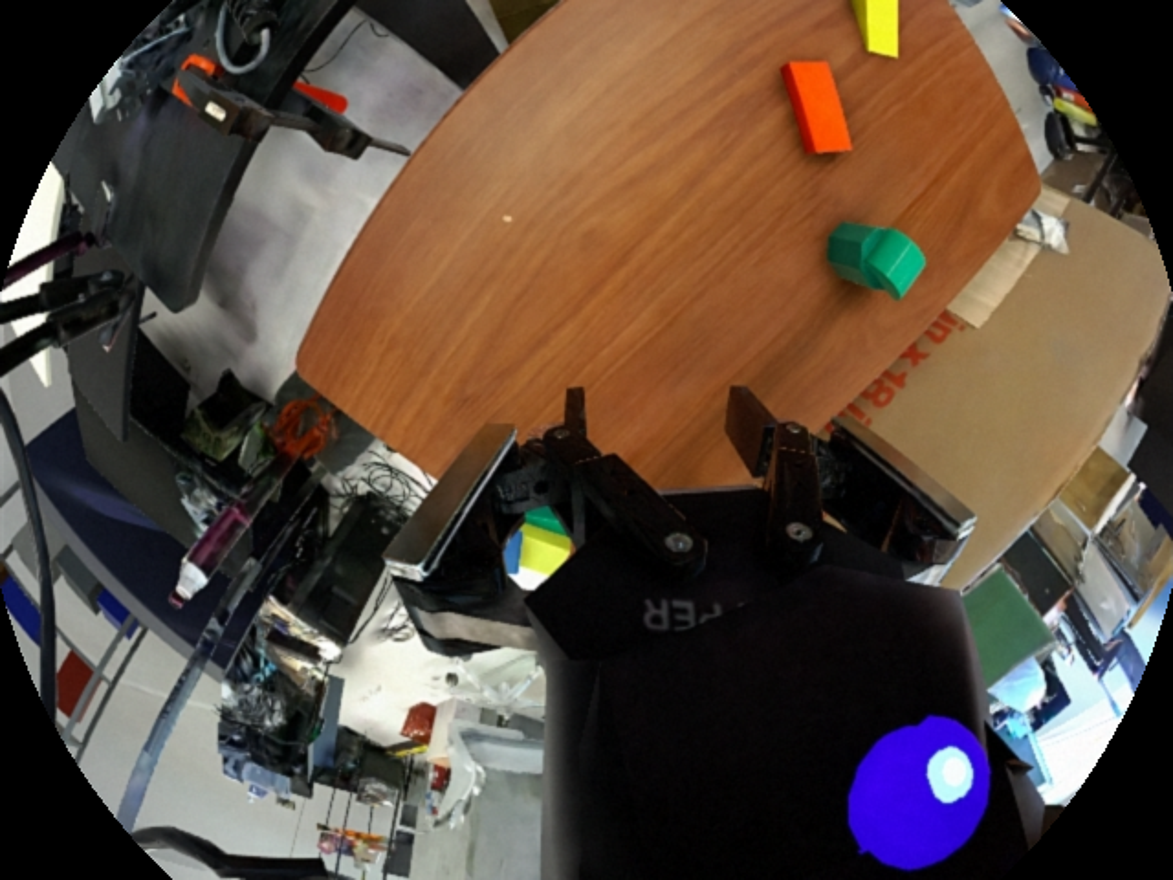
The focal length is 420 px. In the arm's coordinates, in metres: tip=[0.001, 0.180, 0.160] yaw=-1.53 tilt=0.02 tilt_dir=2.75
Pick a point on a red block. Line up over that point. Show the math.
Red block: pixel (833, 136)
Spot straight below the gripper: (631, 335)
Error right in the picture ≈ 0.122 m
Error up in the picture ≈ 0.140 m
Picture right, in the arm's axes = (cos(yaw), sin(yaw)) = (cos(-1.53), sin(-1.53)) = (0.041, -0.999)
Picture up, in the arm's axes = (-sin(yaw), cos(yaw)) = (0.999, 0.041)
Move = error right × picture right + error up × picture up = 0.122 × (0.041, -0.999) + 0.140 × (0.999, 0.041) = (0.145, -0.116) m
New position = tip + move = (0.001, 0.180) + (0.145, -0.116) = (0.146, 0.064) m
Length of the move = √(0.145² + (-0.116)²) = 0.186 m
Already lined up (within 0.02 m)? 0.186 ≥ 0.02, so no
